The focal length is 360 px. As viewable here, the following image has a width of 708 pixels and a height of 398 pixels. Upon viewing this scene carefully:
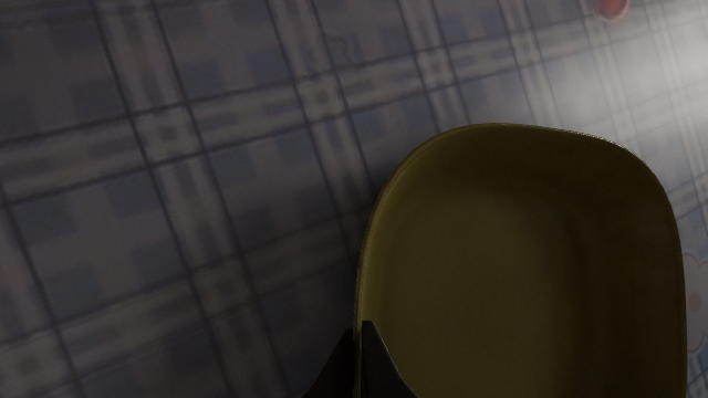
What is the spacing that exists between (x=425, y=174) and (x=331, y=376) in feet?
0.25

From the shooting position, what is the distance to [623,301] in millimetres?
162

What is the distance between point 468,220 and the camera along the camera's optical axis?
14.5 centimetres

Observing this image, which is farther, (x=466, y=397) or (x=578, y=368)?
(x=578, y=368)

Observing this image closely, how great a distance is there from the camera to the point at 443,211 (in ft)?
0.46

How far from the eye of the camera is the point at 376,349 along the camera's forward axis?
8.5cm

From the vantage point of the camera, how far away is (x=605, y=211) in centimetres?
16.1

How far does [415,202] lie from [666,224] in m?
0.11

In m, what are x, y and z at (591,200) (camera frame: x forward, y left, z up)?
(0.161, -0.106, -0.001)

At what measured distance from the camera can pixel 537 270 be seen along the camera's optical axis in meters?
0.16

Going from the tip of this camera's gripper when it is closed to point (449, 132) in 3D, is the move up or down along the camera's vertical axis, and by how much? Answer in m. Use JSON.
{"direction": "up", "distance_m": 0.064}

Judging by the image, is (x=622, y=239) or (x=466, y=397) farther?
(x=622, y=239)

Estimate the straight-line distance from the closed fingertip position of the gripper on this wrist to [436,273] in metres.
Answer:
0.04

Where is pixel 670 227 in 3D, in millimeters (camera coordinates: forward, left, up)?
(149, -131, -12)

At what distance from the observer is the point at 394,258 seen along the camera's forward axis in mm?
132

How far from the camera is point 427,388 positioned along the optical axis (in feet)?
0.44

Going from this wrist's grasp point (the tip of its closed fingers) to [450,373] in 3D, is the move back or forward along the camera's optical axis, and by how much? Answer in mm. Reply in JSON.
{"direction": "forward", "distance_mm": 28}

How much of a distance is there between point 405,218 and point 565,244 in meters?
0.08

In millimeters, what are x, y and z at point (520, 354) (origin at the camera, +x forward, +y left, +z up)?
(151, -70, -65)

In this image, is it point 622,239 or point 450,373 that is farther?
point 622,239

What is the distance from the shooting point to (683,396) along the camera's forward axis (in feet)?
0.48

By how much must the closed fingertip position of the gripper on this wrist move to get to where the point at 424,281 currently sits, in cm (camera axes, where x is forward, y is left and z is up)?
(2.6, -2.5, 1.2)

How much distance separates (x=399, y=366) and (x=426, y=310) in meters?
0.02

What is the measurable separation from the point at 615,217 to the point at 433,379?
10.8cm
